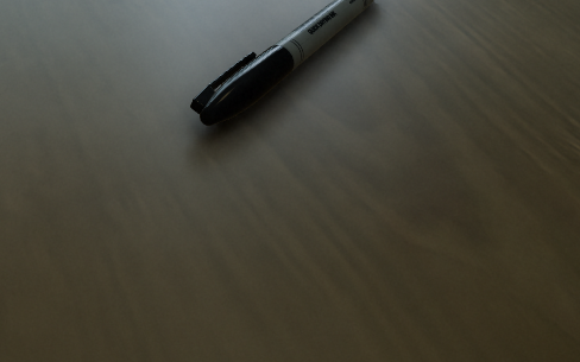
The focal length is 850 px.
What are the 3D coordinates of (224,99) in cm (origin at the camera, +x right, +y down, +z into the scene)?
(-2.2, -2.8, 28.7)

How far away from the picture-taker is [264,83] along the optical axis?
30.1 centimetres

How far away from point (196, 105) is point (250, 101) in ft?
0.07

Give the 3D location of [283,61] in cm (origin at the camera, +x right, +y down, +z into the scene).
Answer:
(-0.3, -4.4, 31.2)

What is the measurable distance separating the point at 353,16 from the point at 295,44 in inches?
1.88

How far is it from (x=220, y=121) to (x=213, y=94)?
11 millimetres

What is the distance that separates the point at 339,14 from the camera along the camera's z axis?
1.143 ft

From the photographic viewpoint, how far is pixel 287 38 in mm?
324

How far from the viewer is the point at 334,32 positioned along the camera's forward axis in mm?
346

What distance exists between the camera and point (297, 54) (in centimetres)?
32.1

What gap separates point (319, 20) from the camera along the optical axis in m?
0.34

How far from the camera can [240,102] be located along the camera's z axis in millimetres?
291

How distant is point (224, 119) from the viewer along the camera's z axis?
28.7 cm

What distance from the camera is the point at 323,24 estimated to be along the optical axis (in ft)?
1.11

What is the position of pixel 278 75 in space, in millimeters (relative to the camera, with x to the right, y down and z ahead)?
(-5, -39, 309)
